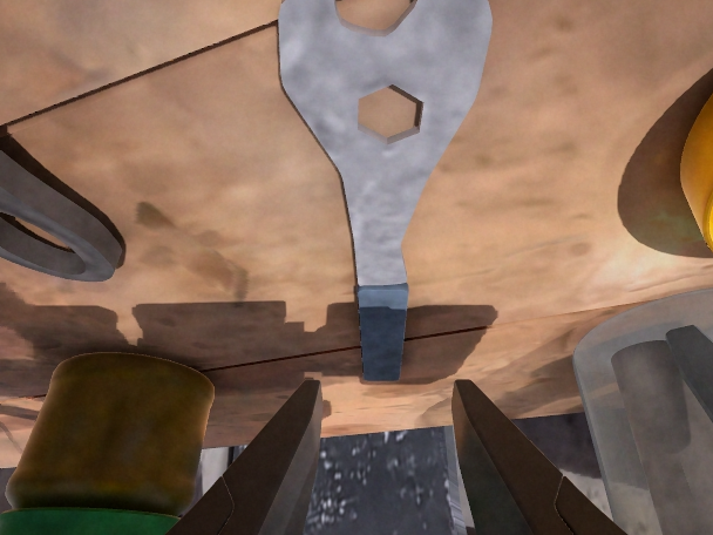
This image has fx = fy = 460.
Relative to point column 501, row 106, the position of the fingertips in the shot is lower.
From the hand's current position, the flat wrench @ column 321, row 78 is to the left.
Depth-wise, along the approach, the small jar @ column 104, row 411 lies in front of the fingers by 4.7cm.
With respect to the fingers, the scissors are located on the left.
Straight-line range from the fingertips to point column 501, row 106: 7.2cm.
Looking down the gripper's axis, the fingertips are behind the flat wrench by 1.9cm.
